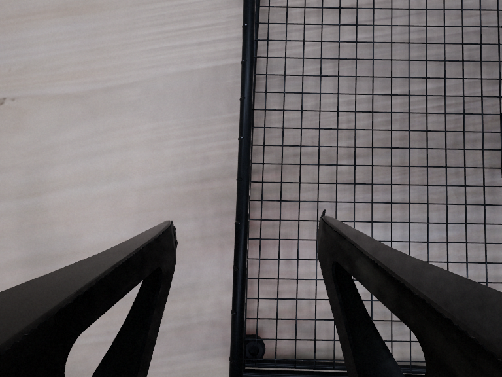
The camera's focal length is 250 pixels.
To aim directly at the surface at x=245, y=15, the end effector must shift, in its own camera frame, up.
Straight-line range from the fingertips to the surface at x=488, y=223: 178mm.
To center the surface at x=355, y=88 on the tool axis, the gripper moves 76mm to the right and 41mm up.
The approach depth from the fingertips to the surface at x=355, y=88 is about 109mm.
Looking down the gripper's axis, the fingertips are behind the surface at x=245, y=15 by 17mm.
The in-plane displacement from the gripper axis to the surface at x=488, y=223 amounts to 163mm to the right and 40mm down.
